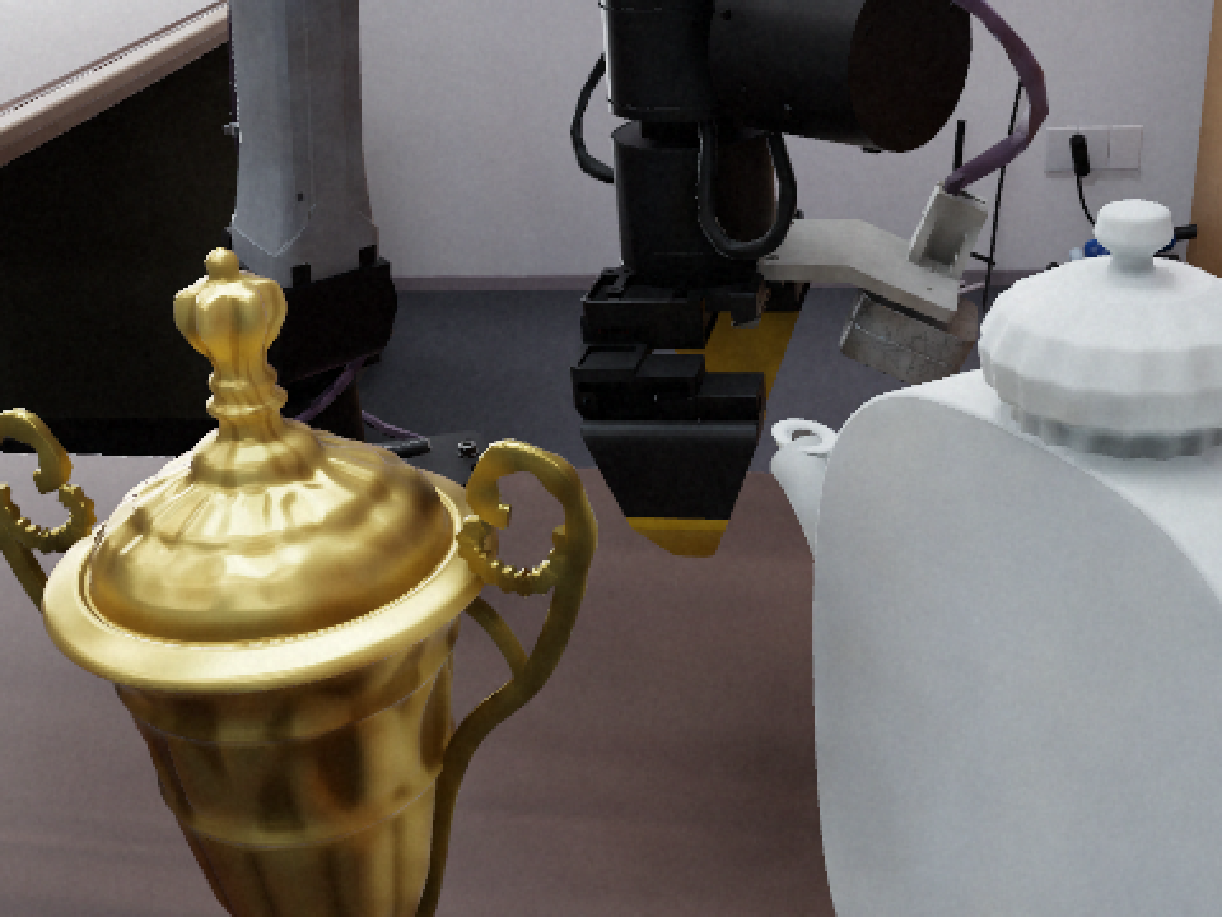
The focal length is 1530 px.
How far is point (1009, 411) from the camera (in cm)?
30.7
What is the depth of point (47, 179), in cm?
227.5
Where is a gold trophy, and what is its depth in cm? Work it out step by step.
Location: (309, 683)
Endpoints: (127, 709), (537, 446)
Size in pixels = √((537 − 127)² + (709 − 446)²) = 487 px
Real size ≈ 9.2 cm
Depth = focal length × real size / size in pixels = 1530 × 9.2 / 487 = 28.9 cm
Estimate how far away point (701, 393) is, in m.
0.506
